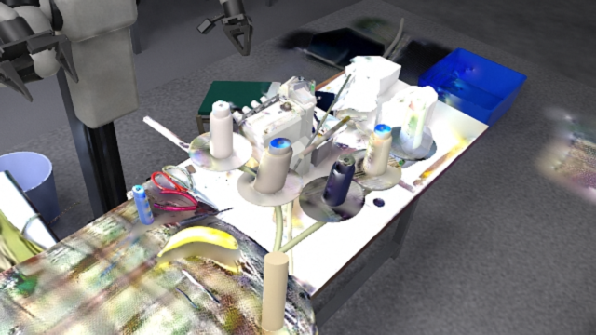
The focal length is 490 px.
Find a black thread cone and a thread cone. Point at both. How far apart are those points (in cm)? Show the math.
Black thread cone: at (332, 197), depth ≈ 99.2 cm
Thread cone: at (224, 128), depth ≈ 96.7 cm
Difference across the image ≈ 25.5 cm
Depth difference = 99.2 - 96.7 = 2.5 cm
Total distance = sqrt(difference across the image^2 + depth difference^2) = sqrt(25.5^2 + 2.5^2) = 25.6 cm
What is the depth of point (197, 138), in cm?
106.1
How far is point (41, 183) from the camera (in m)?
1.991
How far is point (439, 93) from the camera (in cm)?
299.9
